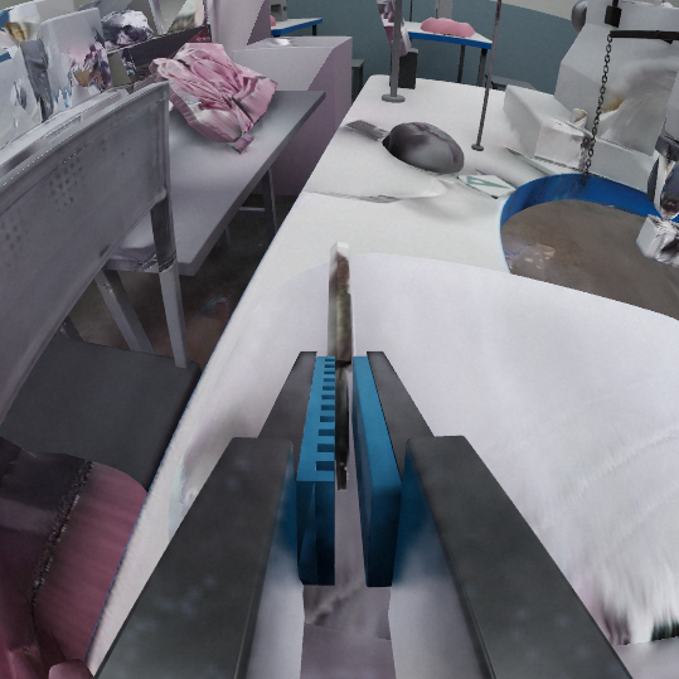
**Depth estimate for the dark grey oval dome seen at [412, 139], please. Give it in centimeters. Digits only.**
37.8

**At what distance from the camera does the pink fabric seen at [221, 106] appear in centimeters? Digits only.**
71.0

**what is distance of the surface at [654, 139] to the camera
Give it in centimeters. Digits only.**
37.0

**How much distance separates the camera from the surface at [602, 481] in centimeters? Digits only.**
9.1

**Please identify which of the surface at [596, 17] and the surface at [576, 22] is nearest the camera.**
surface at [596, 17]

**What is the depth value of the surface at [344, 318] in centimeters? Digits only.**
9.6

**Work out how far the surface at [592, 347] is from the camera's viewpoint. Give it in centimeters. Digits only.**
12.5

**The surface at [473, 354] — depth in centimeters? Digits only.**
12.0

